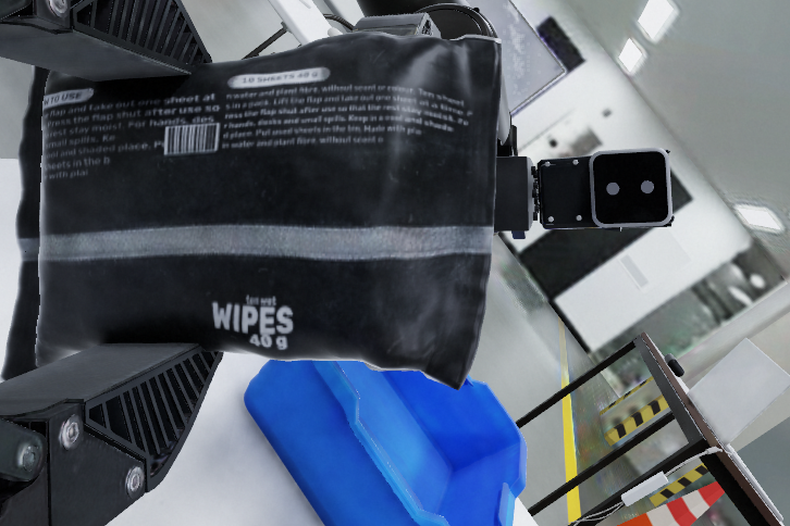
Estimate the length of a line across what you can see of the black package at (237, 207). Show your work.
True span ~ 12.8 cm
Opposite edges: (18, 204), (493, 212)
Span in pixels = sqrt((493 - 18)**2 + (212 - 204)**2) = 475 px
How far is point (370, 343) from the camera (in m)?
0.157
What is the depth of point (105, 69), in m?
0.161
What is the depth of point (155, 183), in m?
0.166
